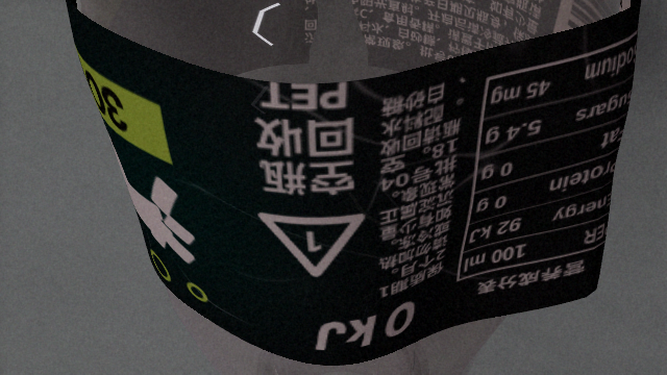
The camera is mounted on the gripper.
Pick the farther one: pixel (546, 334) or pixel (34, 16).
pixel (546, 334)

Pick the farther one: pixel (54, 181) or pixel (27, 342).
pixel (27, 342)

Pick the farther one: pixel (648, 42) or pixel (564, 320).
pixel (564, 320)

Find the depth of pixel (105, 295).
about 18.2 cm

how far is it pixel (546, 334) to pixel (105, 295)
about 10.2 cm

